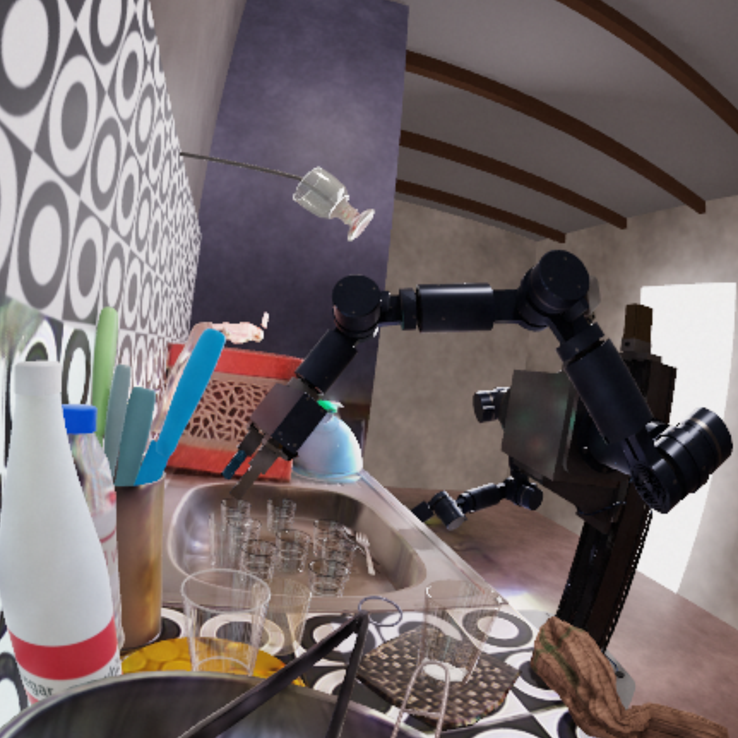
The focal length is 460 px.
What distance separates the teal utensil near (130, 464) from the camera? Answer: 15in.
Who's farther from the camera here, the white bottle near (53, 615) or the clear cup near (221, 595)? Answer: The clear cup.
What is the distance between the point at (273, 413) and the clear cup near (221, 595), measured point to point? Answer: 13in.
